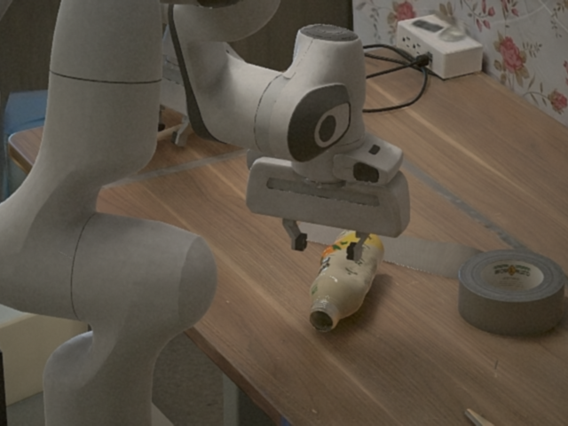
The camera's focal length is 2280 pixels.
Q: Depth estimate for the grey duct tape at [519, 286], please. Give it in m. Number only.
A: 2.9
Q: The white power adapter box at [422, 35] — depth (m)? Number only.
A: 3.5
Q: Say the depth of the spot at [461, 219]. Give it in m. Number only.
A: 3.1
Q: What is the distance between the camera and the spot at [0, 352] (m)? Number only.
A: 2.8
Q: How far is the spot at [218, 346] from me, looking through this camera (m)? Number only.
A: 2.8
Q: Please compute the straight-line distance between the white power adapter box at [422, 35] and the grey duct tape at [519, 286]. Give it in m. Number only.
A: 0.7
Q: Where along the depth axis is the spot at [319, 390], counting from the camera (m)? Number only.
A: 2.7
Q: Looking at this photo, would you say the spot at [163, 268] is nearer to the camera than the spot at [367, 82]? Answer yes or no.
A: Yes.
